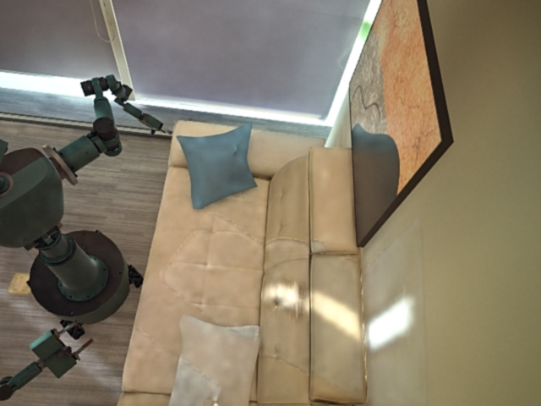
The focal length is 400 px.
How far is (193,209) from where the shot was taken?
7.401 ft

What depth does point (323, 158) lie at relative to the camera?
205.2 centimetres

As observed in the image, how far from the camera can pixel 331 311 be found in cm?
167.7

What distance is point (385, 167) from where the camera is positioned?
158.1 centimetres

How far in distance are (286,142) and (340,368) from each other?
1314 millimetres

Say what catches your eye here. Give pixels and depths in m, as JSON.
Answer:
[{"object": "blue cushion", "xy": [215, 175], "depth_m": 2.203}, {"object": "white cushion", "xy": [227, 367], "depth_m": 1.758}]

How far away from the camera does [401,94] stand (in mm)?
1483

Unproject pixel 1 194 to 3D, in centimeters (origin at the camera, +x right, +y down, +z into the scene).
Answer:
(-83.9, -2.8, 125.0)

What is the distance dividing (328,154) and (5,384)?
1625 mm

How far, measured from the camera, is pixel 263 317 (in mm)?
1986

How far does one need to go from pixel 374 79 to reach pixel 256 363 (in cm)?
145.0

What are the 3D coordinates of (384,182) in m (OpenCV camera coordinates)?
(0.446, -0.081, 1.574)

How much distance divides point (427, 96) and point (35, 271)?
2.084 m

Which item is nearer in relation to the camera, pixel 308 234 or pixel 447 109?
pixel 447 109

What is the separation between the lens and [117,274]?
7.188 feet

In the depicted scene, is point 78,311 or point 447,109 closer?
point 447,109

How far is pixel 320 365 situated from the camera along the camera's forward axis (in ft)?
5.195

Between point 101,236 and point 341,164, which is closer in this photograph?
point 341,164
